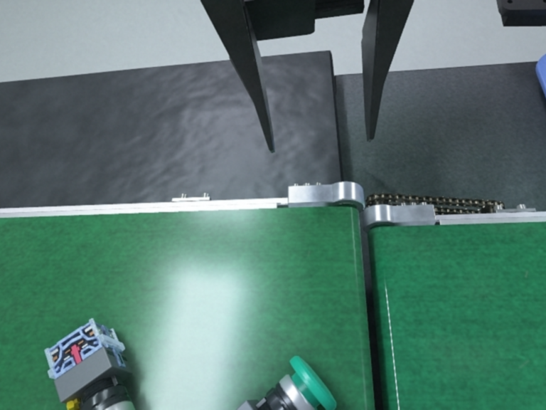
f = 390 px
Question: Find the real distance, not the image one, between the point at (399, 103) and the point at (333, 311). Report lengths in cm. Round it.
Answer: 33 cm or so.

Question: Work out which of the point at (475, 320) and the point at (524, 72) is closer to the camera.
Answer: The point at (475, 320) is closer.

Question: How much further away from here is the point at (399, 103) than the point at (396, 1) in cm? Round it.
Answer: Around 31 cm, I think.

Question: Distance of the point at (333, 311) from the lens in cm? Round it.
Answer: Roughly 29 cm.

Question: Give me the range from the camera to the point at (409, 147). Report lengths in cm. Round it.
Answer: Somewhere near 47 cm.

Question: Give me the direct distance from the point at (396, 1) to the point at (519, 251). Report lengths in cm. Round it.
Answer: About 25 cm apart.

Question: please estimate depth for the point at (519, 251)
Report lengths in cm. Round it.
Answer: That's 33 cm.

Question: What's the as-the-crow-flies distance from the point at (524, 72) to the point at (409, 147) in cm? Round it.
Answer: ~20 cm

